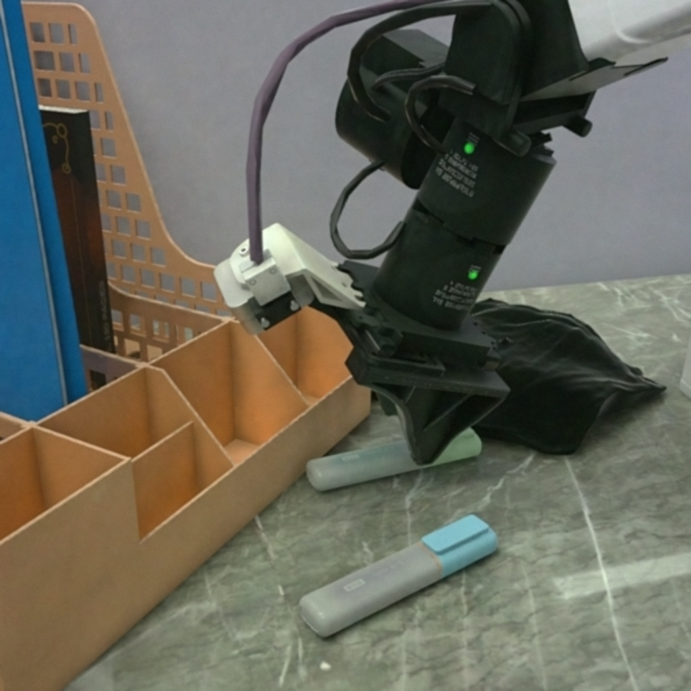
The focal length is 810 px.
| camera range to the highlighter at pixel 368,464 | 51 centimeters |
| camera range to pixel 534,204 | 82 centimeters |
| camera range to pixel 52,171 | 49 centimeters |
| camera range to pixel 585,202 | 84 centimeters |
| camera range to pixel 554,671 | 38 centimeters |
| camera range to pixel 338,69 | 72 centimeters |
